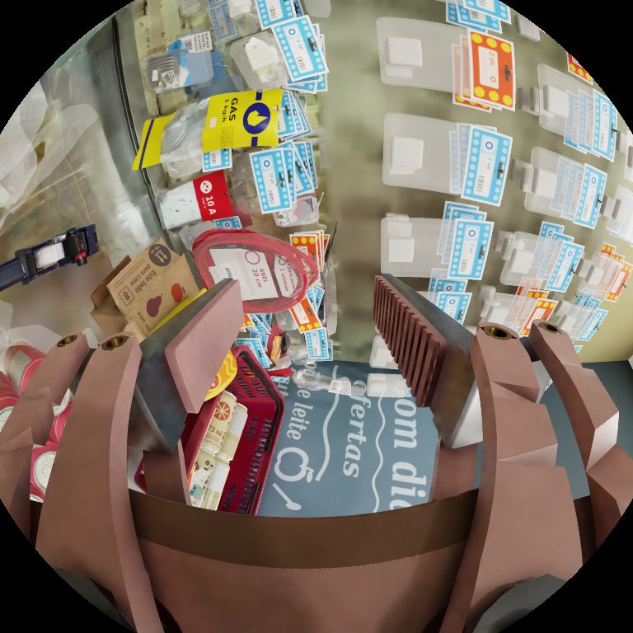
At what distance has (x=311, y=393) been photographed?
79.1 cm

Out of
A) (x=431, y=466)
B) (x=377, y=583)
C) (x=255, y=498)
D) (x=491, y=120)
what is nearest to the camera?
(x=377, y=583)

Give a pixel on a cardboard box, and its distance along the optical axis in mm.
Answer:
[139, 283], 318 mm

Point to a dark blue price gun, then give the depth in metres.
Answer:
[78, 250], 0.209 metres

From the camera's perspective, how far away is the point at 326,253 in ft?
1.914

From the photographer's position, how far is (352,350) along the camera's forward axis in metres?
0.831

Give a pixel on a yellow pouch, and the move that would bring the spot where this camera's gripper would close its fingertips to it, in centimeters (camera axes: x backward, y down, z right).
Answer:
(206,119), offset (-14.5, -26.8, -15.0)

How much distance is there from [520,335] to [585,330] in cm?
25.0

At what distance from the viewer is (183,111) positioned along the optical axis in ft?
0.826

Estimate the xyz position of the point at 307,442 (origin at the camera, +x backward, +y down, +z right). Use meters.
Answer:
(-0.668, 0.365, -0.025)

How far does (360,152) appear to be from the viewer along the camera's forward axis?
40.4cm

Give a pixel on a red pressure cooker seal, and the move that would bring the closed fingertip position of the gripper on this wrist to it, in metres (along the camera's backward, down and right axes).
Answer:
[255,255], offset (-0.269, -0.087, -0.092)

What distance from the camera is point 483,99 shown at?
0.191 m

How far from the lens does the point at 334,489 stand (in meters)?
0.559

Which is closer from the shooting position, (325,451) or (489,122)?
(489,122)

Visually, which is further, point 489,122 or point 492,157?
point 489,122

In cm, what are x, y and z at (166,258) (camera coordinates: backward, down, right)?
(-37.3, -10.0, -26.0)

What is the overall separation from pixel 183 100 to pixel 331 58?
0.320m

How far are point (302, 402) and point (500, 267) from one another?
69.5 centimetres

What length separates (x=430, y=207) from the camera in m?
0.452

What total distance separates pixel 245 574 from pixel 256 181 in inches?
16.25
